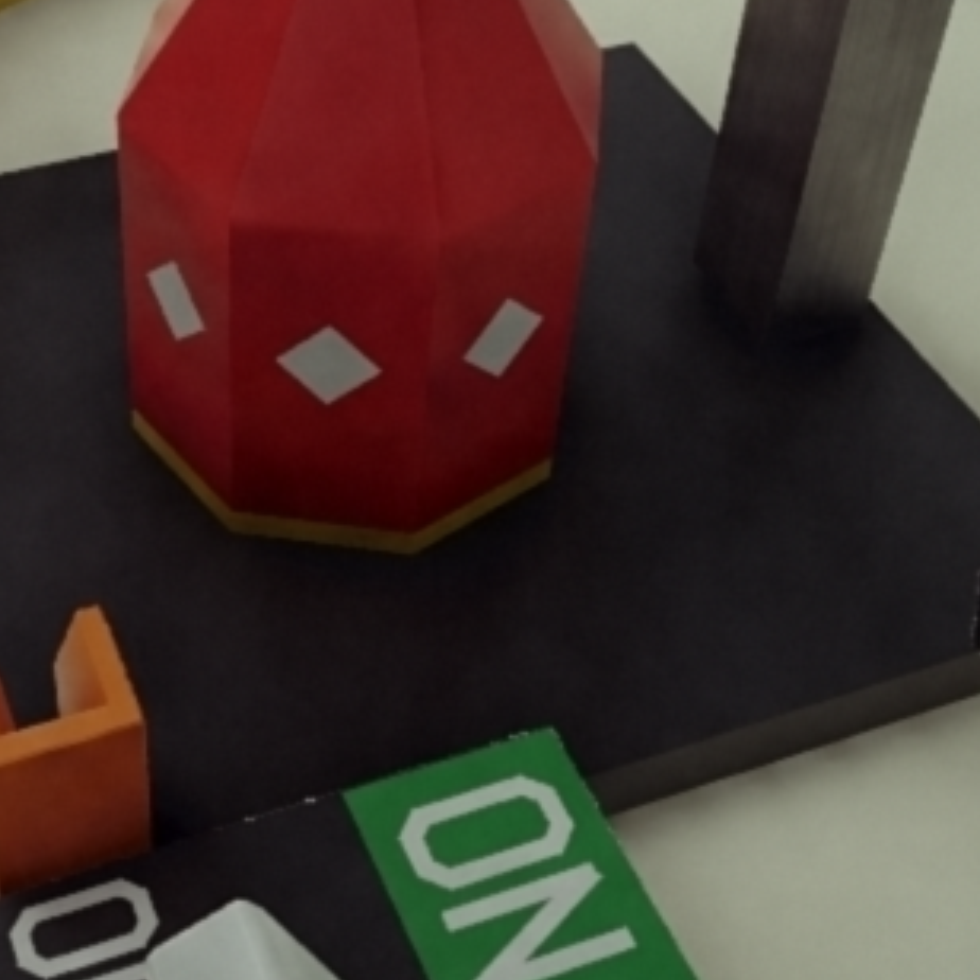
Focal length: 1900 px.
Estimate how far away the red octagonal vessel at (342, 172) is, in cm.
21.1
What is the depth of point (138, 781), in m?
0.182
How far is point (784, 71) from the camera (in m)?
0.240
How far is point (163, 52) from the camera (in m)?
0.210
